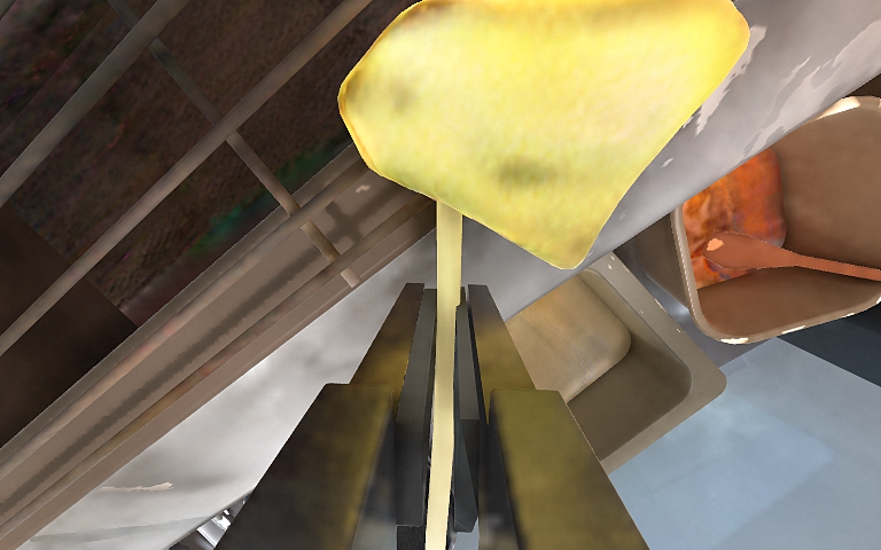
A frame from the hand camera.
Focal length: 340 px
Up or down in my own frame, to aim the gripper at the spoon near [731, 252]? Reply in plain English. The gripper should go down.
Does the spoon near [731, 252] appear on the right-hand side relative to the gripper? yes
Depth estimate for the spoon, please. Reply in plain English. It's 10.4 in away.
